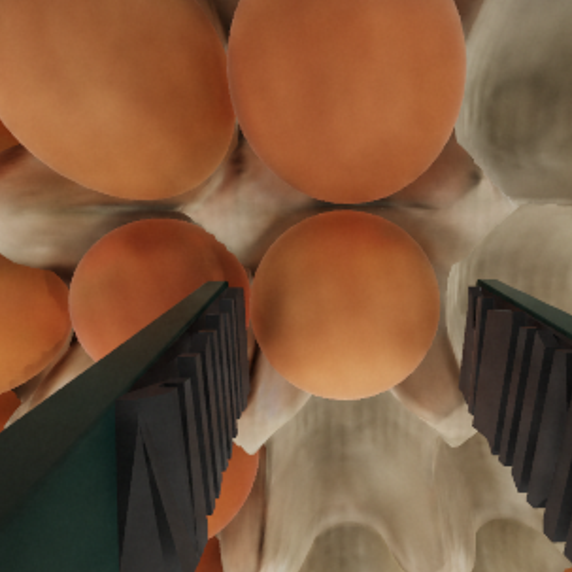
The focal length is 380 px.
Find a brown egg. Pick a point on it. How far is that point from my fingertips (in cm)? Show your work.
Where the fingertips would meet: at (354, 339), depth ≈ 8.0 cm
Brown egg: at (376, 306), depth ≈ 7.2 cm
Ahead = object depth − fingertip depth = 7.2 − 8.0 = -0.8 cm
Right of the fingertips ≈ 0.4 cm
Down from the fingertips ≈ -0.7 cm
Total distance = √(ahead² + right² + down²) = √((-0.8)² + 0.4² + (-0.7)²) = 1.1 cm
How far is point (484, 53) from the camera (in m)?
0.096
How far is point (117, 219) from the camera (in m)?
0.097
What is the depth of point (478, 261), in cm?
12.3
